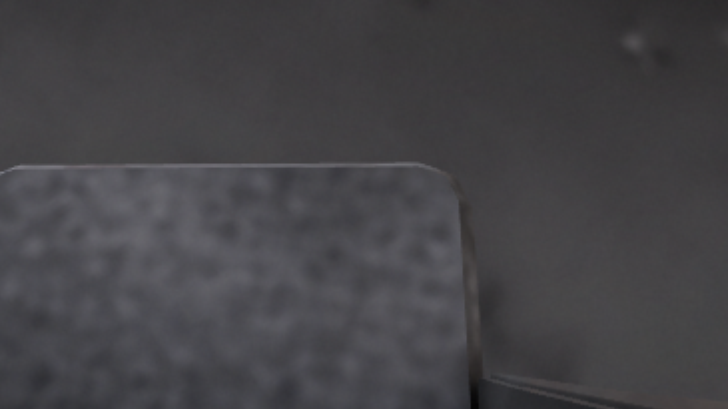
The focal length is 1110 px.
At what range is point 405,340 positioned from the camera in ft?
0.40

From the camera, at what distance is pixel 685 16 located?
0.790 feet

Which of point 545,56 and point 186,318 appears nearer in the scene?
point 186,318

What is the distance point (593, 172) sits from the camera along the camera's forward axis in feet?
0.73

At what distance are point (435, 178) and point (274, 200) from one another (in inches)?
0.74

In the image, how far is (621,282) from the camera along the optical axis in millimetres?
214

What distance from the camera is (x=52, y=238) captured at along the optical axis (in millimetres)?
125

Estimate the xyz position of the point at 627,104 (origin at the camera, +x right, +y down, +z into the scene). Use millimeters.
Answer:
(54, -20, 231)

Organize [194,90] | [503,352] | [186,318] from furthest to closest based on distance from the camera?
[194,90], [503,352], [186,318]

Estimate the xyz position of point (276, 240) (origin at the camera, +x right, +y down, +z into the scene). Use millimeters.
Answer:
(-10, 4, 125)

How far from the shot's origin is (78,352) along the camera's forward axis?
11.9 centimetres

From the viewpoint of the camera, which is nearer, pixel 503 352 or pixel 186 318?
pixel 186 318

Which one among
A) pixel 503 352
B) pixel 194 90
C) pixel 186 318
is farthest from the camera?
pixel 194 90

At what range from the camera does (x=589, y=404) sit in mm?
80

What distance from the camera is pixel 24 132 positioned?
0.731 ft

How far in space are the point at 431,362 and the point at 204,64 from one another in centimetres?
12.7

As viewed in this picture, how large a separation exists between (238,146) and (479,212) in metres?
0.05

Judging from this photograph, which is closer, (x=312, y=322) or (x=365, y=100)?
(x=312, y=322)

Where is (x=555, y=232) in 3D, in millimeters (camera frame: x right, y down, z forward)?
(37, 5, 218)

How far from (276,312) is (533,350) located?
0.316 ft

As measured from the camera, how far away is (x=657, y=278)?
0.21m

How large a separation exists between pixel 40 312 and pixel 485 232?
113 millimetres
